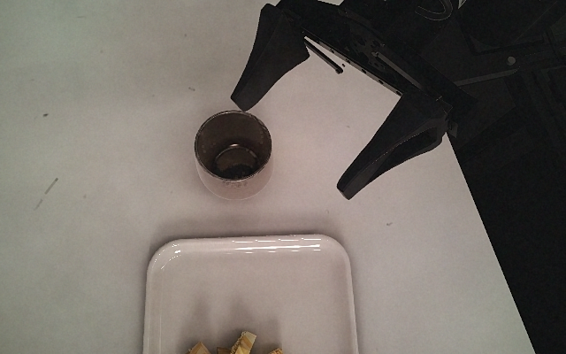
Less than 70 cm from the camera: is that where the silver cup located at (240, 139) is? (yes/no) yes
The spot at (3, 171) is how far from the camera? 40.7 cm
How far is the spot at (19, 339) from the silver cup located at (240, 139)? 27.4 cm
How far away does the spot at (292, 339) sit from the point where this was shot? 37.4 cm
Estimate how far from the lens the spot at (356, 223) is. 41.3 cm
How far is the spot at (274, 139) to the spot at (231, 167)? 5.8 cm
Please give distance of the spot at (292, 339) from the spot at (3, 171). 33.4 cm
